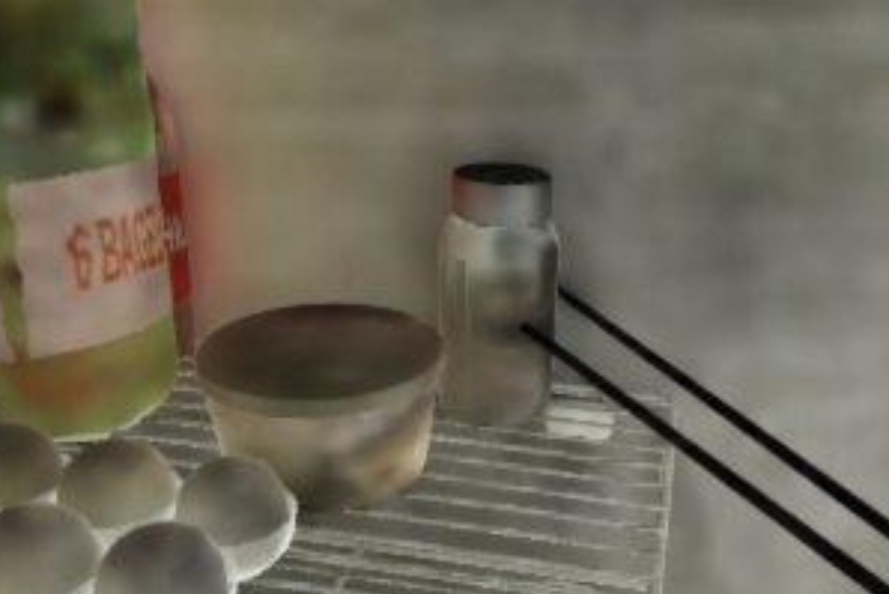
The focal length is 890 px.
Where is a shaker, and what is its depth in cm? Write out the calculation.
Location: (496, 368)
Edge pixels: (499, 161), (499, 426)
Apparent size = 426 - 161 = 265 px
Physical size ≈ 14.4 cm
Distance = focal length × physical size / apparent size = 890 × 14.4 / 265 = 48.4 cm
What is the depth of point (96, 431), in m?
0.460
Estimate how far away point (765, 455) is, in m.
0.556
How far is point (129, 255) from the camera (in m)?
0.434
